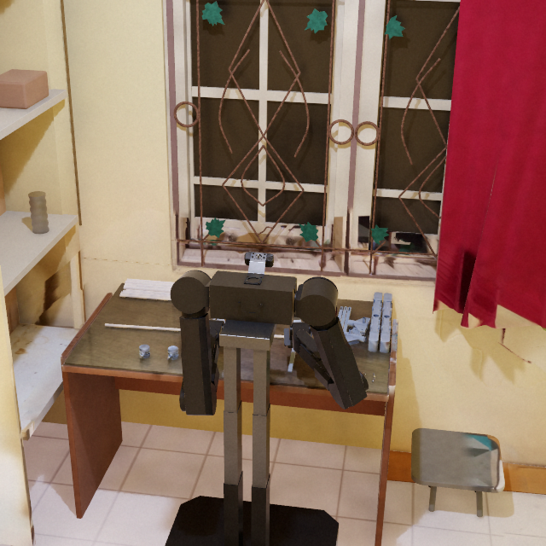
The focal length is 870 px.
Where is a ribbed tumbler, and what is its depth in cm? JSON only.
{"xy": [37, 210], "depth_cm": 348.0}
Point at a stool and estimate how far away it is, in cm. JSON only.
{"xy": [479, 467], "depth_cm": 363.8}
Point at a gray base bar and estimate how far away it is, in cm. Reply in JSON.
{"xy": [373, 343], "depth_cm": 332.8}
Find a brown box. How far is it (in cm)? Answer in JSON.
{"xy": [26, 95], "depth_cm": 317.7}
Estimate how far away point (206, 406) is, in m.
2.81
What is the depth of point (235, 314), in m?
2.71
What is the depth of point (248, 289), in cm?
266.7
